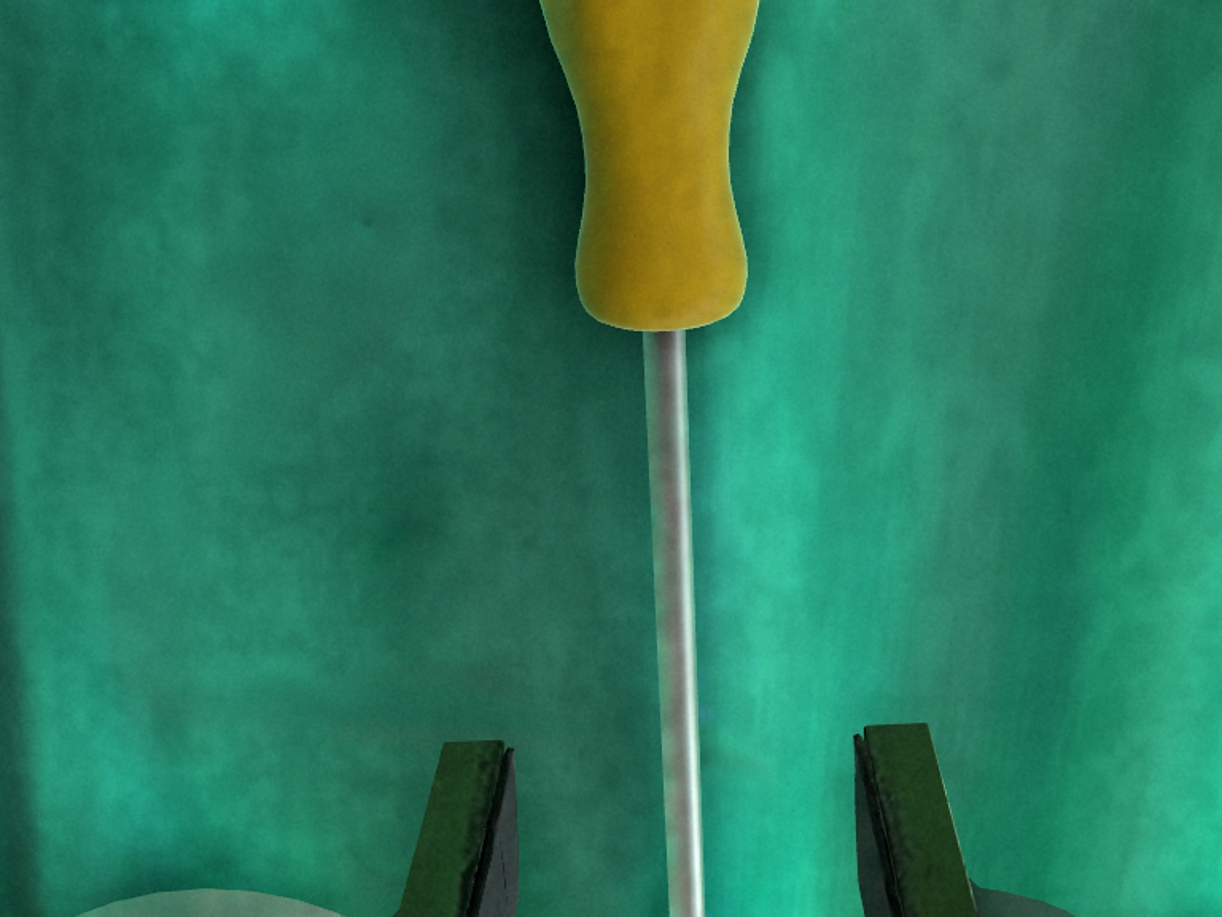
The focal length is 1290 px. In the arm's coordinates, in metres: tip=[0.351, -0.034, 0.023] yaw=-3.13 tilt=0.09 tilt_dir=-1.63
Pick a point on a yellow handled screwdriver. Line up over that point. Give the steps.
Yellow handled screwdriver: pixel (684, 258)
Spot straight below the gripper: (684, 667)
Offset right in the picture ≈ 0.003 m
Offset up in the picture ≈ 0.062 m
Picture right, in the arm's axes = (cos(yaw), sin(yaw)) = (cos(-3.13), sin(-3.13)) = (-1.000, -0.012)
Picture up, in the arm's axes = (-sin(yaw), cos(yaw)) = (0.012, -1.000)
Move = offset right · picture right + offset up · picture up = 0.003 · (-1.000, -0.012) + 0.062 · (0.012, -1.000) = (-0.002, -0.062) m
Target = tip + move = (0.351, -0.034) + (-0.002, -0.062) = (0.349, -0.096) m
Distance to move = √((-0.002)² + (-0.062)²) = 0.062 m
Already lined up (within 0.02 m)? 0.062 ≥ 0.02, so no
